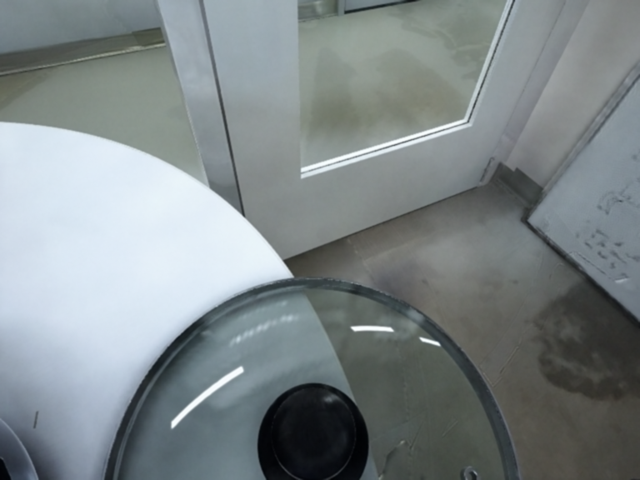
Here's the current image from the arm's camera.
Q1. Find the distance between the spot at pixel [532, 312] and the spot at pixel [102, 417].
(1) 248.1 cm
(2) 117.4 cm
A1. (2)

Q2. Find the distance between the spot at pixel [610, 88] and the spot at pixel [532, 10].
(1) 18.0 cm
(2) 32.7 cm
(3) 107.8 cm
(4) 59.3 cm
A2. (2)

Q3. Find the distance between the spot at pixel [392, 285] and the spot at pixel [415, 172].
(1) 60.8 cm
(2) 36.6 cm
A3. (2)

